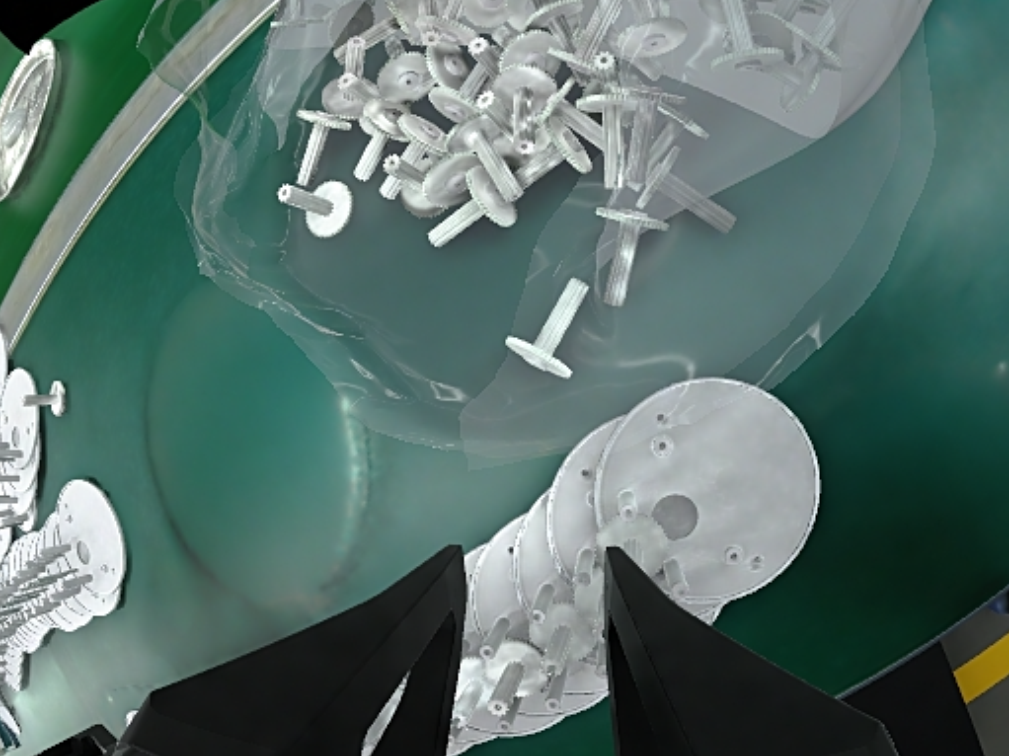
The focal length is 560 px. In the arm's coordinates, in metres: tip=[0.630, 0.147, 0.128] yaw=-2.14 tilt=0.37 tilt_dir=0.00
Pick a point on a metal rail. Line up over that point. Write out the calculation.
Metal rail: pixel (72, 222)
Going straight down, the gripper lands at: (575, 511)
Error right in the picture: about -0.293 m
Error up in the picture: about 0.120 m
Picture right, in the arm's axes = (cos(yaw), sin(yaw)) = (cos(-2.14), sin(-2.14)) = (-0.539, -0.842)
Picture up, in the arm's axes = (-sin(yaw), cos(yaw)) = (0.842, -0.539)
Move = error right * picture right + error up * picture up = -0.293 * (-0.539, -0.842) + 0.120 * (0.842, -0.539) = (0.259, 0.182) m
Target = tip + move = (0.630, 0.147) + (0.259, 0.182) = (0.889, 0.329) m
Length of the move = sqrt(0.259^2 + 0.182^2) = 0.317 m
Already lined up (within 0.02 m)? 0.317 >= 0.02, so no
